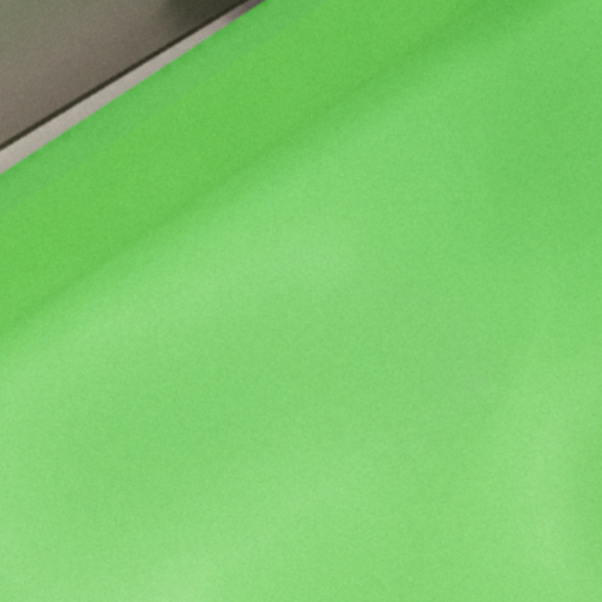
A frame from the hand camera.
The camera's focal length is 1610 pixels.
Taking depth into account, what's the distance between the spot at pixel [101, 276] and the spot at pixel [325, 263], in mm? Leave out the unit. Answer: 40
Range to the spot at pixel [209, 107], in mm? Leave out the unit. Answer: 283
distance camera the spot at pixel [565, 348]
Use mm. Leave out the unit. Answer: 283
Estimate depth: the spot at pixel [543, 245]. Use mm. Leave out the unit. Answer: 290
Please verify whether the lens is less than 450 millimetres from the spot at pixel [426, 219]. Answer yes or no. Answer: yes
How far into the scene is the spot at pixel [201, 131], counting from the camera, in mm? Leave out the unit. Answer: 284
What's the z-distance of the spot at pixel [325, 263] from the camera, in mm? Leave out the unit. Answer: 286
